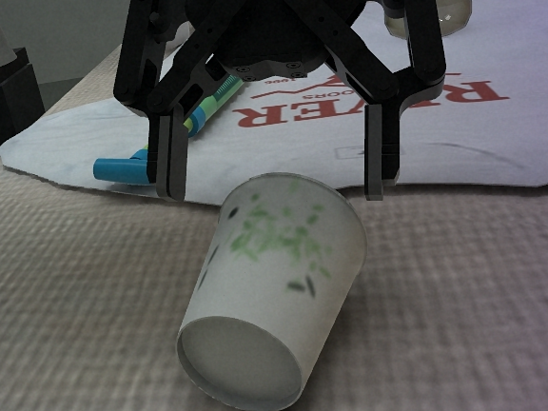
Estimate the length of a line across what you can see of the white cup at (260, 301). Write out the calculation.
Real size ≈ 10.3 cm
Endpoints: (213, 398), (319, 180)
Size in pixels = √((319 - 213)² + (398 - 180)²) = 242 px
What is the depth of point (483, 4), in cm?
81.9
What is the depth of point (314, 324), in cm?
23.3
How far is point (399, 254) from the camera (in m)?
0.33
